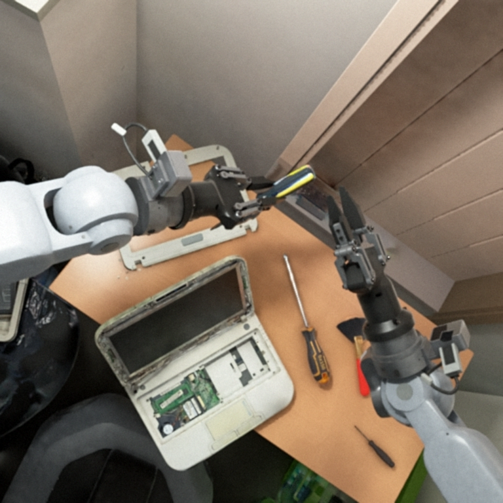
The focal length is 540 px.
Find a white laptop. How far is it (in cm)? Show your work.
Pixel: (180, 395)
Edge pixels: (133, 403), (263, 330)
Apparent size = sqrt((263 - 133)^2 + (403 - 330)^2) = 149 px
True size ≈ 26.4 cm
Depth = focal length * true size / apparent size = 540 * 26.4 / 149 = 95.7 cm
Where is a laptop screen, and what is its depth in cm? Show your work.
Pixel: (169, 330)
Edge pixels: (115, 356), (242, 283)
Apparent size = sqrt((242 - 115)^2 + (356 - 283)^2) = 146 px
True size ≈ 23.4 cm
Depth = focal length * true size / apparent size = 540 * 23.4 / 146 = 86.5 cm
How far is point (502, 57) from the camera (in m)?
0.66
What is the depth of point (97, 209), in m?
0.60
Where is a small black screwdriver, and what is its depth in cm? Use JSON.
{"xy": [378, 451], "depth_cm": 101.9}
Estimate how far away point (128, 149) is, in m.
0.66
